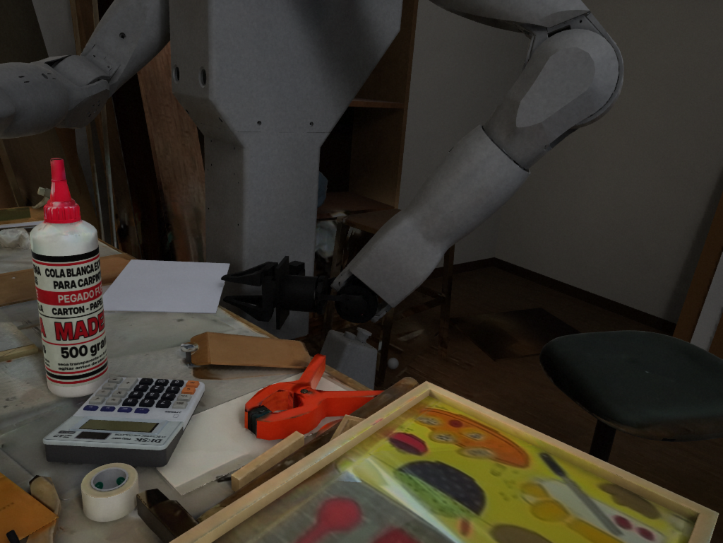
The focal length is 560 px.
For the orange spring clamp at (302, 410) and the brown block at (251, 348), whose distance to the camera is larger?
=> brown block
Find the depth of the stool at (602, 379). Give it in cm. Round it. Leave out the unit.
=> 113
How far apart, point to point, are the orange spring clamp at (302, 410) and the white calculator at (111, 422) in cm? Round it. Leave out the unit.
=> 18
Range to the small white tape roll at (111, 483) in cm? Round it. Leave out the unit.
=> 47
